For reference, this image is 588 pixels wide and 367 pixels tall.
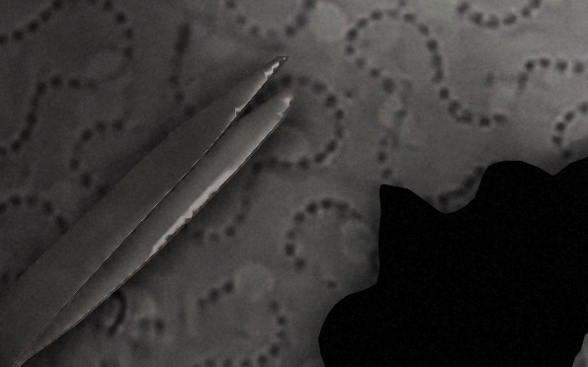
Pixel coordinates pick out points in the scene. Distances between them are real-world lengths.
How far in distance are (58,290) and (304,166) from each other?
60 millimetres

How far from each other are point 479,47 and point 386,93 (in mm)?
24

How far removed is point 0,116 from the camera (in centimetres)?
21.4

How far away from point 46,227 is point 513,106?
0.110 metres

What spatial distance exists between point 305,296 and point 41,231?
61 mm

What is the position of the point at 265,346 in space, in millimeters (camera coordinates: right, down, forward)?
(-6, 36, 209)

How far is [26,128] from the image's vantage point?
8.42 inches

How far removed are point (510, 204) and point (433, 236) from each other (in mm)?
18

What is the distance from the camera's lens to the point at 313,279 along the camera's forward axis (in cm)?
21.0

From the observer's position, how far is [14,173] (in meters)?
0.215

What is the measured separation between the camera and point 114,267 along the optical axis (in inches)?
8.14

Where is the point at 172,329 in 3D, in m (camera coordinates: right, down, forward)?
(-0.027, 0.033, 0.212)

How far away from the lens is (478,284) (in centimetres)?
20.0

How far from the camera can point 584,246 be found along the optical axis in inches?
7.99

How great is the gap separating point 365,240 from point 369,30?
1.88 inches

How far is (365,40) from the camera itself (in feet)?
0.704

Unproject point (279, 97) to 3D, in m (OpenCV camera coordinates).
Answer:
(-0.003, -0.018, 0.201)

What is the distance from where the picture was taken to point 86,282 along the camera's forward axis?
0.205m
